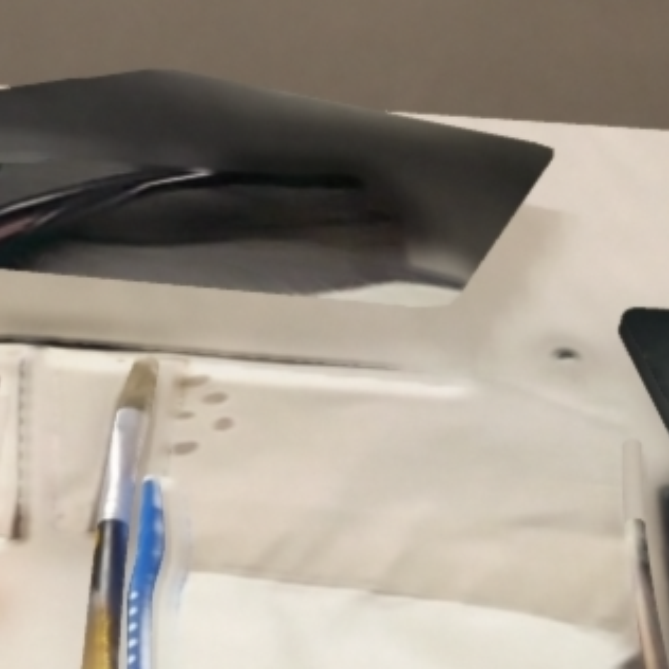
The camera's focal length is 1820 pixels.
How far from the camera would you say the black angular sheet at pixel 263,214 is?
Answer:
0.52 m.
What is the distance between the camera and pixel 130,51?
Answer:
0.82 m.
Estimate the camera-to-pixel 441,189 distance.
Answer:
0.55 m.
